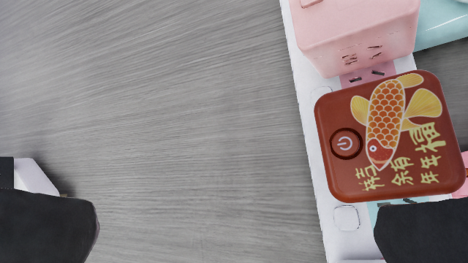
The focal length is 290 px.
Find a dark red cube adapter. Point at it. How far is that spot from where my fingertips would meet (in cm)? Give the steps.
Where the fingertips would meet: pixel (233, 195), depth ≈ 8.0 cm
Dark red cube adapter: pixel (385, 139), depth ≈ 13.4 cm
Forward = object depth - fingertip depth = 13.4 - 8.0 = 5.4 cm
Right of the fingertips ≈ 7.0 cm
Down from the fingertips ≈ -1.4 cm
Total distance = sqrt(forward^2 + right^2 + down^2) = sqrt(5.4^2 + 7.0^2 + (-1.4)^2) = 9.0 cm
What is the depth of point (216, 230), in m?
0.27
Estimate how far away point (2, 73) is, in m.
0.52
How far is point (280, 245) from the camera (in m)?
0.24
